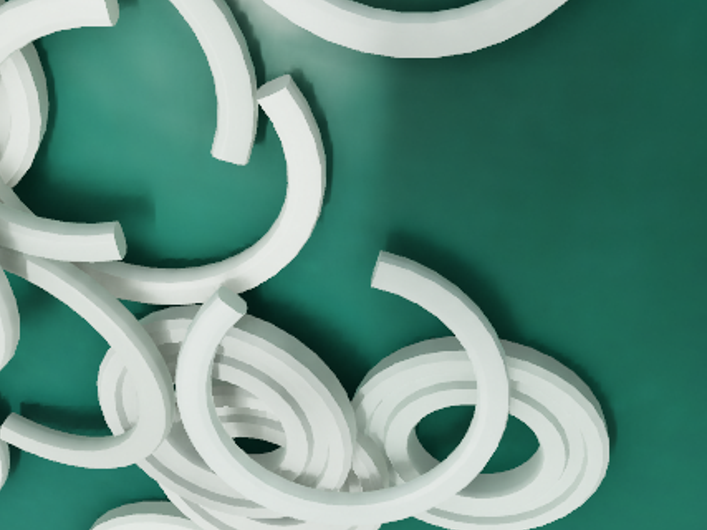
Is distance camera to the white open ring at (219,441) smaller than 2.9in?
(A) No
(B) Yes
A
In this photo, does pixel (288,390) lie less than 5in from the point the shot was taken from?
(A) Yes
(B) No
B
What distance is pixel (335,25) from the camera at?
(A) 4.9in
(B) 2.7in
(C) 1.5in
A
